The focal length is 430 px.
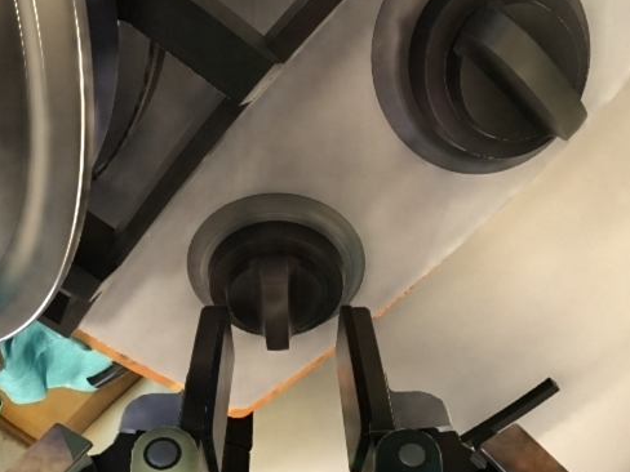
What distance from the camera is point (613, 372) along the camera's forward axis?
4.140ft

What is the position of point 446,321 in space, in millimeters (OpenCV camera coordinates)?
(315, 207, 990)

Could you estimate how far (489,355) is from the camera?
1.087 metres

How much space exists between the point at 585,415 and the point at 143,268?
189.9 cm

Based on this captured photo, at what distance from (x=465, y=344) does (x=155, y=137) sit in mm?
1089

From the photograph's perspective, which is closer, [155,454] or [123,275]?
[155,454]

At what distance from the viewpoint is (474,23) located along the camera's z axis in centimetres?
7.1

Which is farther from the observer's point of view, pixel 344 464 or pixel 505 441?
pixel 344 464

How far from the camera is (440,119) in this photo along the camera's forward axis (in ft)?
0.289

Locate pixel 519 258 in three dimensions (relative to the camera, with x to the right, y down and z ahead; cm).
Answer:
(46.3, 5.5, 90.0)

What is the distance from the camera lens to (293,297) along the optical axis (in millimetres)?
109

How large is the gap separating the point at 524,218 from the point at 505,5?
87.0cm

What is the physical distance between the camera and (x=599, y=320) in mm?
1072

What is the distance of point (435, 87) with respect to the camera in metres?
0.084

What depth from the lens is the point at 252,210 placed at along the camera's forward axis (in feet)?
0.349

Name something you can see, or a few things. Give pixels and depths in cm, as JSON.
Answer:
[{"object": "stove knob", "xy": [296, 293], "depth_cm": 10.9}]

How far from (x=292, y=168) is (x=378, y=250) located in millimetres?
35

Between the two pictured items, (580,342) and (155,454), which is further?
(580,342)
